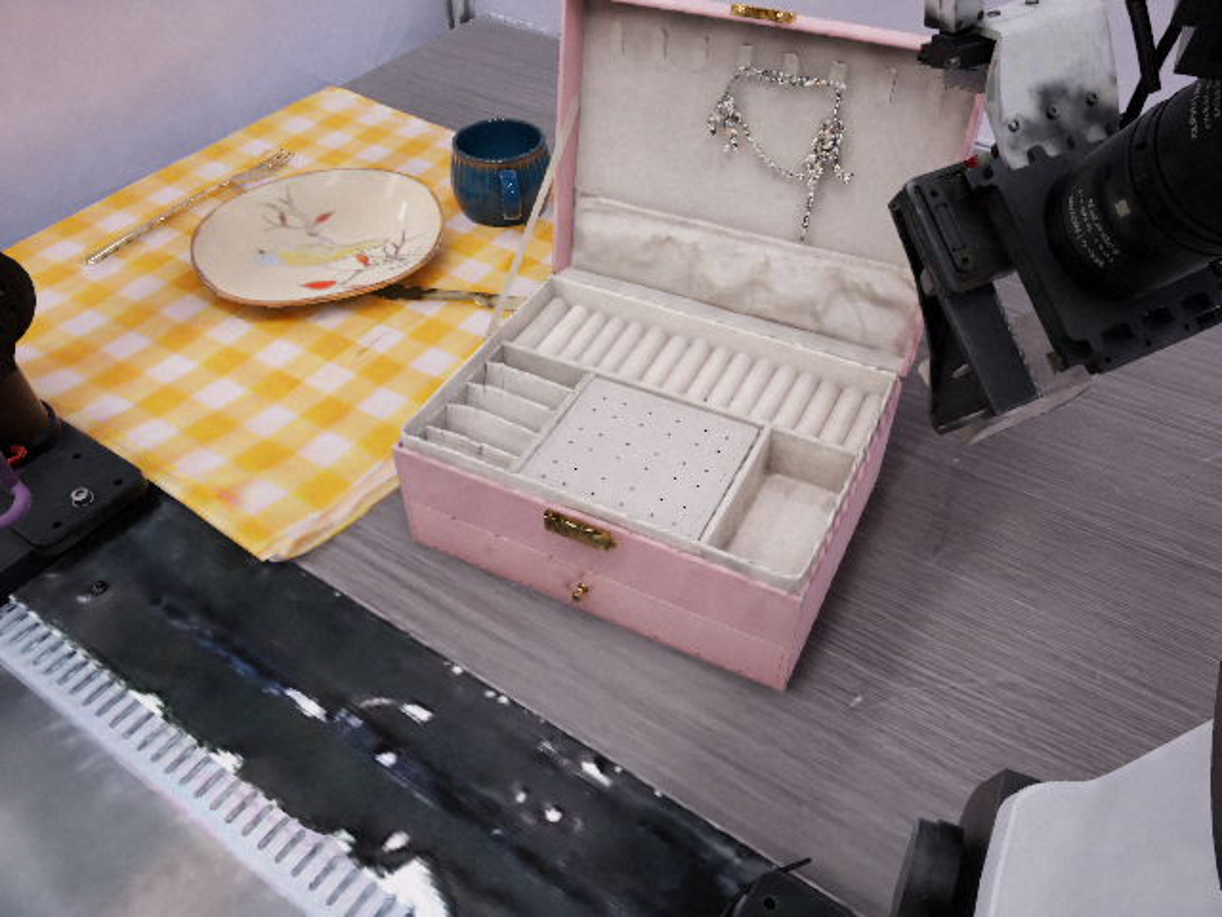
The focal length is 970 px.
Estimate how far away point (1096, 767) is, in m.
0.461
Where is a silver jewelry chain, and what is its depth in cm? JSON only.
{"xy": [835, 113], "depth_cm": 50.6}
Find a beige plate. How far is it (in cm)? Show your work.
Pixel: (359, 211)
Edge pixels: (191, 257), (442, 215)
Apparent size = √((442 - 191)² + (257 - 215)²) = 254 px
Real size ≈ 19.5 cm
Distance = focal length × real size / apparent size = 970 × 19.5 / 254 = 74.5 cm
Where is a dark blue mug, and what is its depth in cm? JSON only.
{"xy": [489, 195], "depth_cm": 78.2}
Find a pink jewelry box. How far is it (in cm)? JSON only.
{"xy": [764, 337], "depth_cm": 56.3}
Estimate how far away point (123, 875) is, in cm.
43.2
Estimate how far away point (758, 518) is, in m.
0.516
